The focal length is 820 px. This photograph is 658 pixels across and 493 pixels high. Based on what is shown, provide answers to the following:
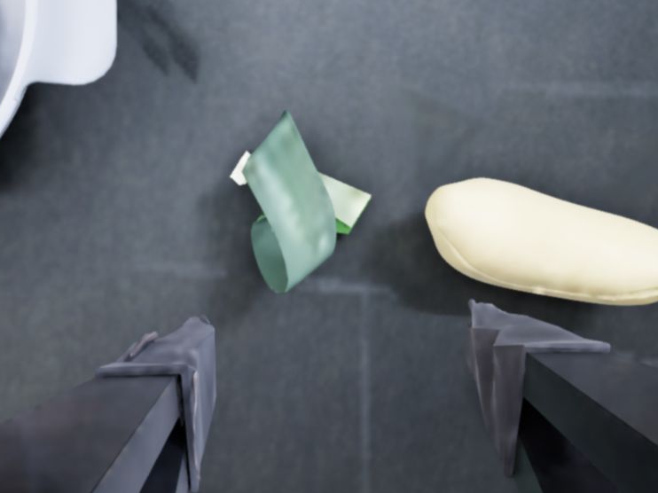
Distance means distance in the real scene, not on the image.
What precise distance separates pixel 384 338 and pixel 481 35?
10.7 cm

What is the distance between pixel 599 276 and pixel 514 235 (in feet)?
0.117

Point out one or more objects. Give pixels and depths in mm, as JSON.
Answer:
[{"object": "toy banana", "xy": [567, 265], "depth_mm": 260}]

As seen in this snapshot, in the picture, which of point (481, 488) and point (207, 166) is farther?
point (481, 488)

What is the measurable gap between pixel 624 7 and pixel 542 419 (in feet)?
0.687

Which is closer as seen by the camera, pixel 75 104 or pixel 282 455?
pixel 75 104

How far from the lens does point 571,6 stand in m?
0.287

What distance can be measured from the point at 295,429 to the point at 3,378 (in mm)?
97

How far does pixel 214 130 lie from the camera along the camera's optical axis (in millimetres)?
258

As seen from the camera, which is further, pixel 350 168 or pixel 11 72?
pixel 350 168

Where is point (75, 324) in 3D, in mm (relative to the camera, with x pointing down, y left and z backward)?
(25, 79, -254)

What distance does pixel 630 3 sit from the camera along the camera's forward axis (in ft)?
0.961

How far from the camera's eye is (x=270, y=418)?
0.908 ft

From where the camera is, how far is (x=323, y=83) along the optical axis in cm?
26.6

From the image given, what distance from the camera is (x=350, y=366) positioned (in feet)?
0.927

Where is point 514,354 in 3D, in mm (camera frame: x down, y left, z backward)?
(16, -27, -122)

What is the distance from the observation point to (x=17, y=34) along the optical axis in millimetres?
214

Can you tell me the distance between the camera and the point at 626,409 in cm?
9.6
